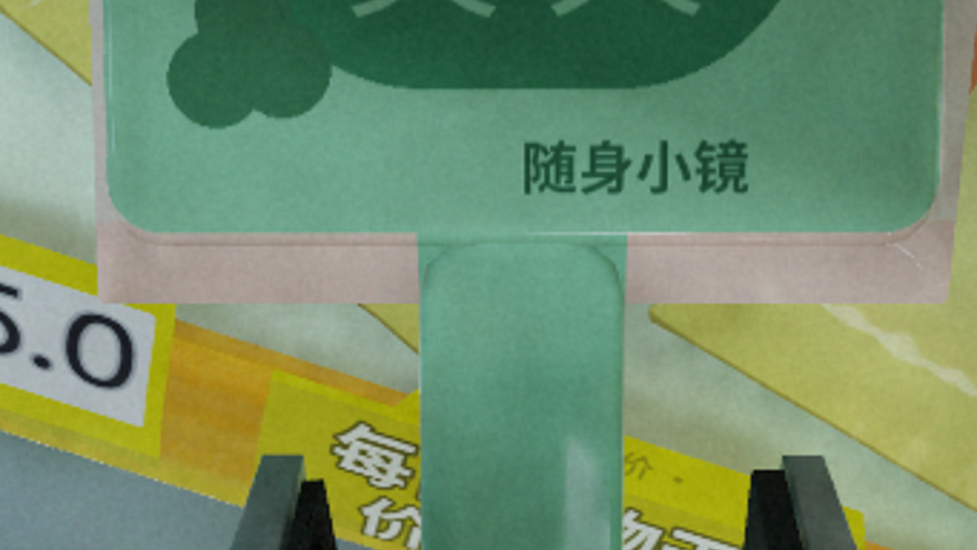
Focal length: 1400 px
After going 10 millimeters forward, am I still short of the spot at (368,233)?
Yes.
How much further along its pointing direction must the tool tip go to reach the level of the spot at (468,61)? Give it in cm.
About 3.5 centimeters.
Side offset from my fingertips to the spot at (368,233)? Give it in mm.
18 millimeters to the left or so.
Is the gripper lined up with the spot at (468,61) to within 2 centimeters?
No.
